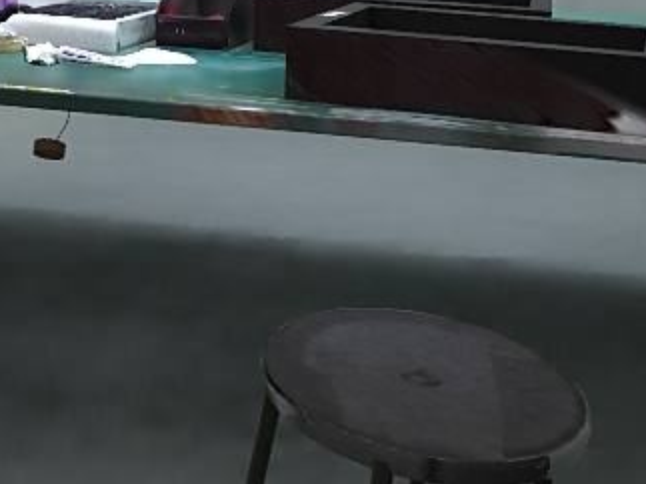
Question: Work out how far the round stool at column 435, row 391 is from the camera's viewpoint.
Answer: Around 1.07 m

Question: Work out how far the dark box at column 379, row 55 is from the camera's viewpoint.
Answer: Around 1.56 m

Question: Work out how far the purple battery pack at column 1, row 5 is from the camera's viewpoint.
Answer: Around 1.66 m

